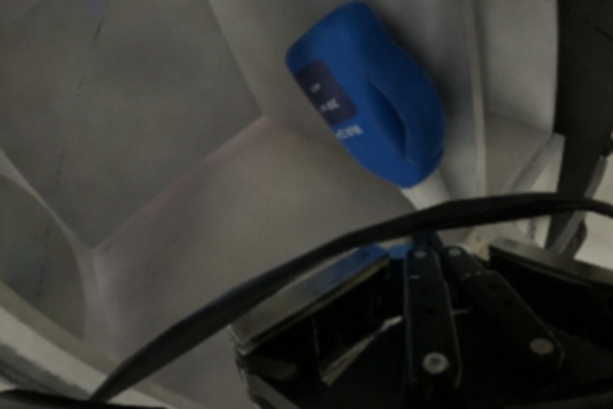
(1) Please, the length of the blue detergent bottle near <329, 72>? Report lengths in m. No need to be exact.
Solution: 0.10
